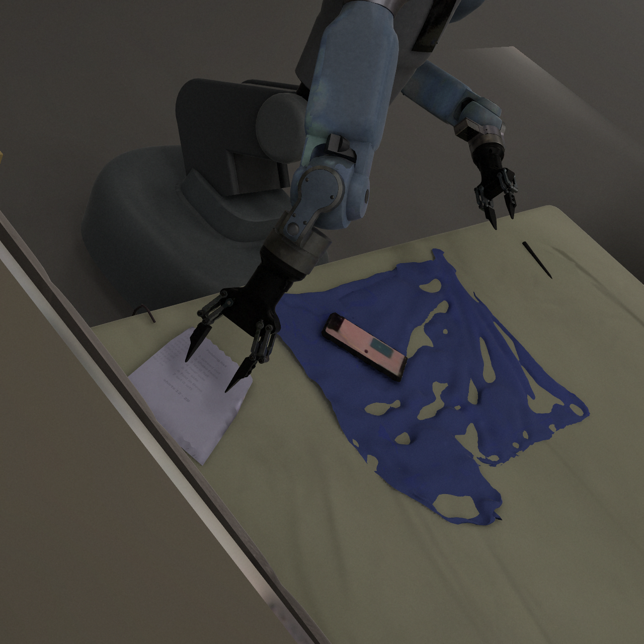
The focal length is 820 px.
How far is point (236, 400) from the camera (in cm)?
120.6
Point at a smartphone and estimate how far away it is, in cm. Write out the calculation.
Location: (379, 360)
Edges: (326, 322), (403, 370)
Apparent size = √((403 - 326)² + (370 - 322)²) = 91 px
Real size ≈ 16.3 cm
Depth = focal length · real size / apparent size = 820 · 16.3 / 91 = 146.9 cm
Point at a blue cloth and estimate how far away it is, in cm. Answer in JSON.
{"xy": [424, 479], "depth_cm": 129.3}
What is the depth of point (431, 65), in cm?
193.3
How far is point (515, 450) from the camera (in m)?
1.479
